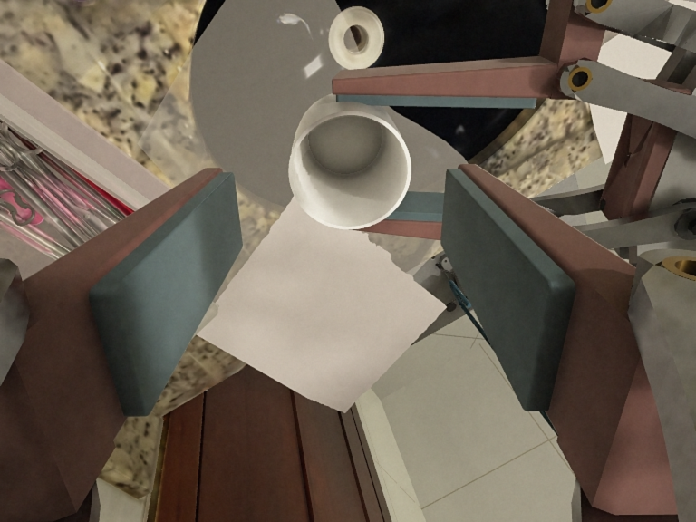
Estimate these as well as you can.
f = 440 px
Could a parallel gripper set to 20 mm close around the small cup?
[A] No [B] Yes
Answer: [A] No
Which has the larger distance to the camera, the silver scissors or the small cup?
[A] the silver scissors [B] the small cup
Answer: [A] the silver scissors
camera to the metallic instrument located at [28, 182] distance pls
[A] 325 mm [B] 513 mm [C] 809 mm
Answer: [A] 325 mm
